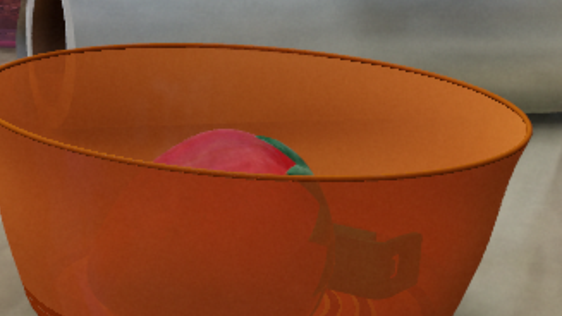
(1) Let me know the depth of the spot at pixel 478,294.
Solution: about 0.359 m
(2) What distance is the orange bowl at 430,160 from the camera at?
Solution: about 0.361 m
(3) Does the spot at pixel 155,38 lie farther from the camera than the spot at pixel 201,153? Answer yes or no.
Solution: yes
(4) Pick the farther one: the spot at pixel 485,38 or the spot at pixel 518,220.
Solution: the spot at pixel 485,38
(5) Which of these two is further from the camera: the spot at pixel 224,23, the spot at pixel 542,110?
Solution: the spot at pixel 542,110
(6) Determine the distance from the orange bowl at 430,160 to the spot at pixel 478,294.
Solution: about 0.034 m
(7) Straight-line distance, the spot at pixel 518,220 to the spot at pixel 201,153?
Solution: about 0.153 m
